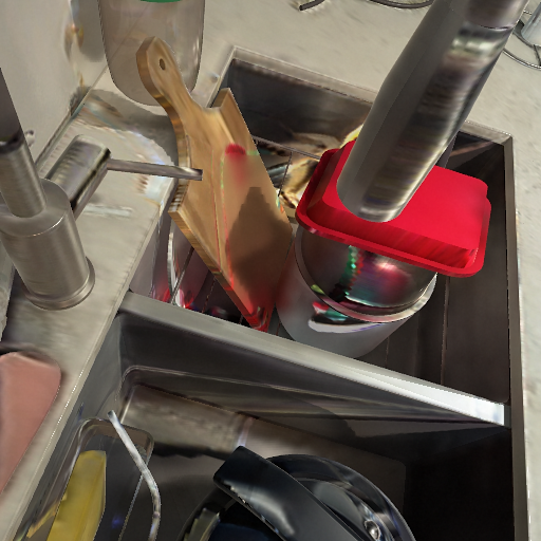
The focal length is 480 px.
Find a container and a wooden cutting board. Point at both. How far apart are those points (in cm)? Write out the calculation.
Container: at (333, 336), depth: about 62.8 cm
Wooden cutting board: at (243, 192), depth: about 62.7 cm
Offset across the image: about 22.2 cm
Depth offset = 62.8 - 62.7 = 0.1 cm
Straight-line distance = sqrt(offset across the image^2 + depth offset^2) = sqrt(22.2^2 + 0.1^2) = 22.2 cm
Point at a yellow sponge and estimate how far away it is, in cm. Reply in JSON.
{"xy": [85, 479], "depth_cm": 38.7}
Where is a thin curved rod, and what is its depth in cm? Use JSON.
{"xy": [142, 467], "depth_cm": 40.0}
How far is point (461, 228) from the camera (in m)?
0.498
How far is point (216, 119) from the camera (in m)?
0.559
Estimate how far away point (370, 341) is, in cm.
63.9
